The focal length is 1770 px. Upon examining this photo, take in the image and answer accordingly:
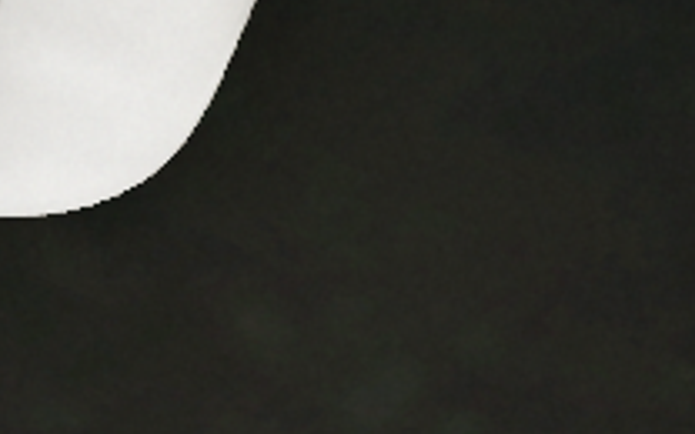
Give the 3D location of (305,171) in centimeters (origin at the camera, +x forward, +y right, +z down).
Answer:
(24.2, -0.6, -0.6)

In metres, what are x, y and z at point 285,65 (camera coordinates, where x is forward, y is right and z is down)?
(0.230, -0.008, -0.020)

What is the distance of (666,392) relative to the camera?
27.7 cm

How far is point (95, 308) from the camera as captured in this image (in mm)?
256

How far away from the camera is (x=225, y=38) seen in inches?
7.72

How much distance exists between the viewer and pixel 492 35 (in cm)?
23.0

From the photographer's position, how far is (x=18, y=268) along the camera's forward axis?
249mm

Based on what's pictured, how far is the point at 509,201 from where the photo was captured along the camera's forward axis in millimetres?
249

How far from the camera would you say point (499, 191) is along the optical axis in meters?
0.247

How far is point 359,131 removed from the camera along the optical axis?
238 mm

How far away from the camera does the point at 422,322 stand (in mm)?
263
